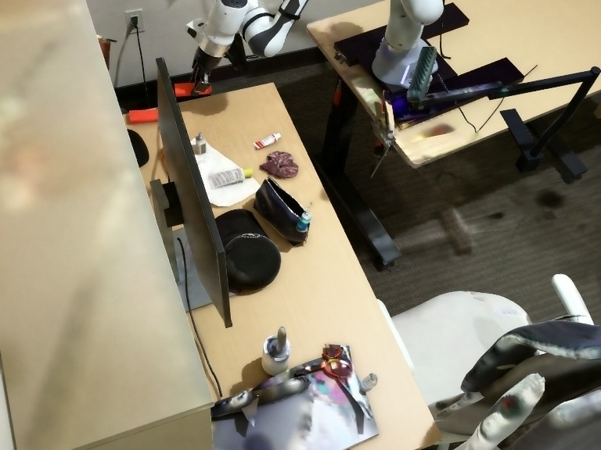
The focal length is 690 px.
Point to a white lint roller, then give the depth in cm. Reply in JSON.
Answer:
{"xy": [271, 364], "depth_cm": 165.6}

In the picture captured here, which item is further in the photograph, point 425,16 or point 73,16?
point 425,16

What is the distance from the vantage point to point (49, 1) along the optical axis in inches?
50.32

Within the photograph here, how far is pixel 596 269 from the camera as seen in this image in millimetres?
2890

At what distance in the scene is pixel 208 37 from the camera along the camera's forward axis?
187.8 cm

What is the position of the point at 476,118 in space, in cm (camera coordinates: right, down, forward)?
(58.2, -35.4, 230.0)

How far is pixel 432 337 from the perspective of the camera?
7.000 feet

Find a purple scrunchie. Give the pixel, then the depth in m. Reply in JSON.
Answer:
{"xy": [272, 164], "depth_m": 2.056}

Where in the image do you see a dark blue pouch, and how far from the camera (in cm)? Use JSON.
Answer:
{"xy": [283, 215], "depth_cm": 186.4}

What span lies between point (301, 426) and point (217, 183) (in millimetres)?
741

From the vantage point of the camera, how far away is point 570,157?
3.092 meters

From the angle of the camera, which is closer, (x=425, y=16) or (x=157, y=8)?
(x=425, y=16)

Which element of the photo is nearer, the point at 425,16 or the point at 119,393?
the point at 119,393

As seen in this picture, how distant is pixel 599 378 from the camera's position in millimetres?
1536

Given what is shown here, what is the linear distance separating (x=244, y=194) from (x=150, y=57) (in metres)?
1.271

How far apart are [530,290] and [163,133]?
183.0 centimetres

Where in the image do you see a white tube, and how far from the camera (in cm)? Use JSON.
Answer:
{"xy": [235, 176], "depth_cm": 200.6}

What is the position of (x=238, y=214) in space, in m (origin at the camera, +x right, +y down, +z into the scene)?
(-0.175, -0.030, 1.953)

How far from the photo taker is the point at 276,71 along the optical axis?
131.53 inches

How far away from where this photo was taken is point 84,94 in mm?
1166

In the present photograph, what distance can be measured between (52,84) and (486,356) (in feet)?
3.297
